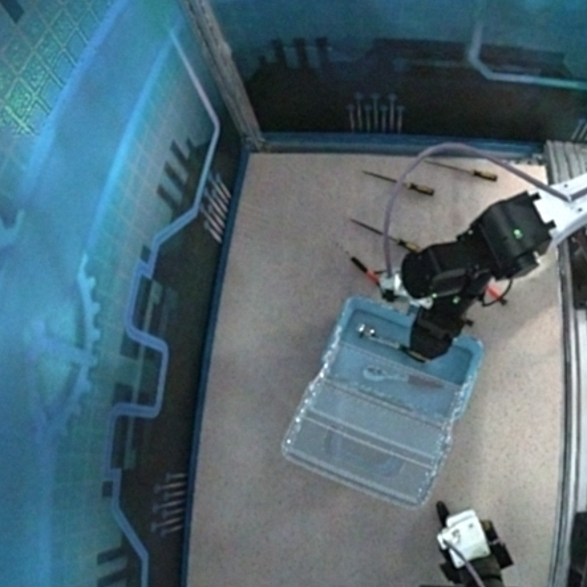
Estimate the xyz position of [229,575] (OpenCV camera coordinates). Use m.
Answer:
(-0.139, 0.560, 0.771)

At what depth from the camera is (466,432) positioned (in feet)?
2.535

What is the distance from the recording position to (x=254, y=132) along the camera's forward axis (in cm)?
103.6

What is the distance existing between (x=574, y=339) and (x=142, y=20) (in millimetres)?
965

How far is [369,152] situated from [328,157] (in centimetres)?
14.8

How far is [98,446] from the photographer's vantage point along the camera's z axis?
1.882ft

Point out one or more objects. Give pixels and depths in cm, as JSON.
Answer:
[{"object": "clear blue tool box", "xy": [351, 422], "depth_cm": 71.4}]

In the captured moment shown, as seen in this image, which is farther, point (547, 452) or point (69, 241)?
point (547, 452)

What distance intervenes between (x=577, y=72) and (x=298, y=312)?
0.751 m

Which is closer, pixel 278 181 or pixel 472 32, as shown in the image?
pixel 472 32

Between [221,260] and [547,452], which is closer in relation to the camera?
[547,452]

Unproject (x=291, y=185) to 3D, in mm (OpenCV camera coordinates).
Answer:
(-6, -243, 993)

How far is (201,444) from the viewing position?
0.860 metres

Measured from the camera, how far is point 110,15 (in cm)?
49.2

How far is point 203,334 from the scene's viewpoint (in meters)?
0.924

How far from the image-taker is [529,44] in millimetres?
650

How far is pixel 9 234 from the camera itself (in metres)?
0.407

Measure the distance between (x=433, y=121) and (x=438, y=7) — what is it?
0.329 m
